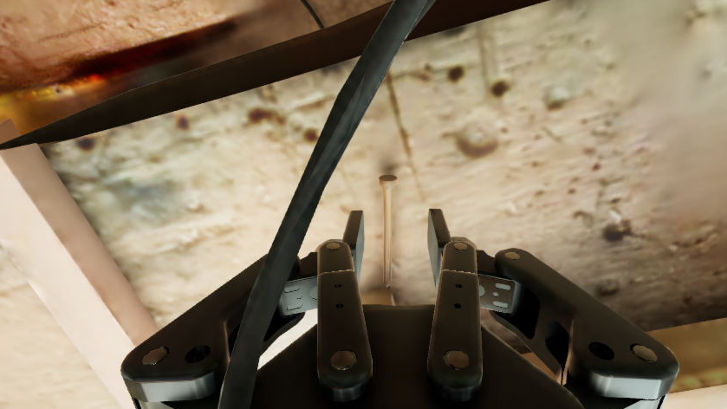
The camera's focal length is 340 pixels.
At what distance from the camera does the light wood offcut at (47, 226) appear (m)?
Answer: 0.184 meters
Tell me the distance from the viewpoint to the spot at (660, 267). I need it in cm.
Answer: 19.1 centimeters
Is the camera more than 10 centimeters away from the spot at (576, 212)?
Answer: yes
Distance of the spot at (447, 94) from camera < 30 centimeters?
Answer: yes
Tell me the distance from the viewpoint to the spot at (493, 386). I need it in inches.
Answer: 3.0 inches
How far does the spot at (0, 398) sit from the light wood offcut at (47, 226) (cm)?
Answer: 17.4 centimeters
